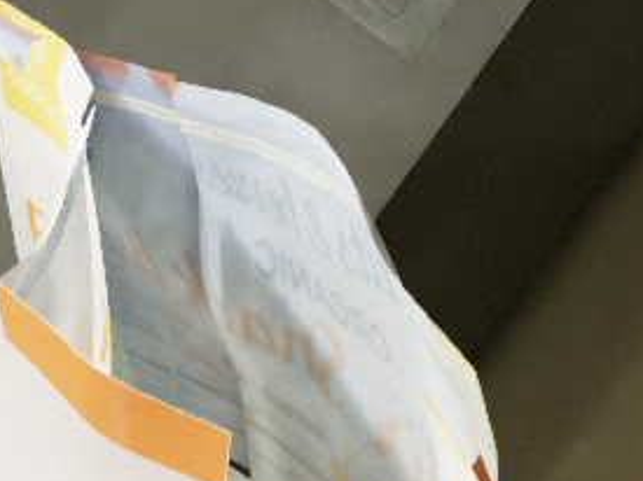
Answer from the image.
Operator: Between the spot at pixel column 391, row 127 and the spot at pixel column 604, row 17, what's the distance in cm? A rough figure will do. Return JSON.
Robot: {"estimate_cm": 16}
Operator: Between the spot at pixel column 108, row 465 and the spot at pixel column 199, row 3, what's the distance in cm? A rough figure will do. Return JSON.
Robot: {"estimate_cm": 51}
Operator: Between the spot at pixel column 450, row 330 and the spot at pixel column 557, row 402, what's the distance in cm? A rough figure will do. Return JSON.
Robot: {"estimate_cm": 12}
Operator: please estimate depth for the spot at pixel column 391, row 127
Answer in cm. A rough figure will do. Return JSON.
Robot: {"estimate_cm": 65}
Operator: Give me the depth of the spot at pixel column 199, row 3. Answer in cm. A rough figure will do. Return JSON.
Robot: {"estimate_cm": 60}
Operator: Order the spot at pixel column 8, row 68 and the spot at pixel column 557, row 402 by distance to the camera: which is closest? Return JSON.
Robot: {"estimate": "spot at pixel column 8, row 68"}
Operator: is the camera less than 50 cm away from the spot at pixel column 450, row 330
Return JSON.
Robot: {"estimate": false}
